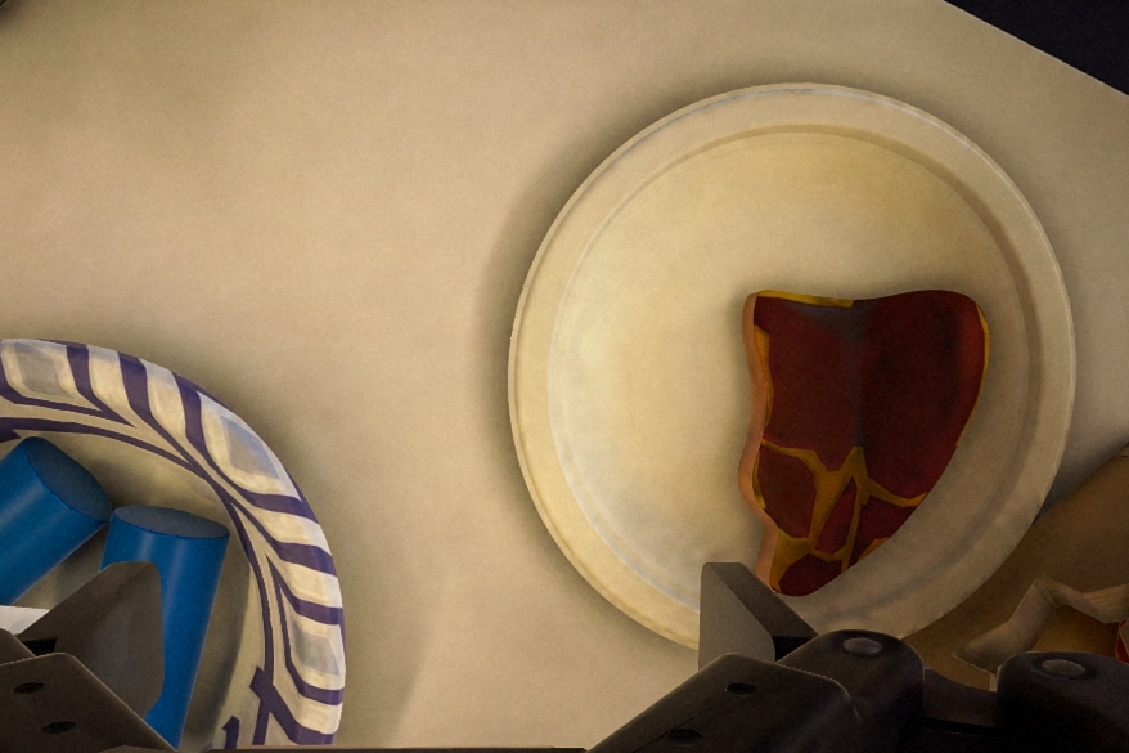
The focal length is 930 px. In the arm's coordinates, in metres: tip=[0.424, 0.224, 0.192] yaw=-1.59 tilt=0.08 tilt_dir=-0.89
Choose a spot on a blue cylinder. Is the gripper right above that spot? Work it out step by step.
Blue cylinder: pixel (45, 519)
Spot straight below the gripper: (426, 501)
Offset right in the picture: about -0.090 m
Offset up in the picture: about 0.002 m
Picture right, in the arm's axes = (cos(yaw), sin(yaw)) = (cos(-1.59), sin(-1.59)) = (-0.019, -1.000)
Picture up, in the arm's axes = (-sin(yaw), cos(yaw)) = (1.000, -0.019)
Move = offset right * picture right + offset up * picture up = -0.090 * (-0.019, -1.000) + 0.002 * (1.000, -0.019) = (0.004, 0.090) m
Goal = tip + move = (0.424, 0.224) + (0.004, 0.090) = (0.428, 0.314) m
Length of the move = sqrt(0.004^2 + 0.090^2) = 0.090 m
Lined up (within 0.02 m)? 0.090 >= 0.02, so no
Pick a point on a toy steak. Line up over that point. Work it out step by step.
Toy steak: pixel (881, 431)
Spot straight below the gripper: (426, 501)
Offset right in the picture: about 0.123 m
Offset up in the picture: about 0.019 m
Picture right, in the arm's axes = (cos(yaw), sin(yaw)) = (cos(-1.59), sin(-1.59)) = (-0.019, -1.000)
Picture up, in the arm's axes = (-sin(yaw), cos(yaw)) = (1.000, -0.019)
Move = offset right * picture right + offset up * picture up = 0.123 * (-0.019, -1.000) + 0.019 * (1.000, -0.019) = (0.017, -0.123) m
Goal = tip + move = (0.424, 0.224) + (0.017, -0.123) = (0.441, 0.101) m
Length of the move = sqrt(0.017^2 + (-0.123)^2) = 0.124 m
Lined up already (within 0.02 m)? 0.124 >= 0.02, so no
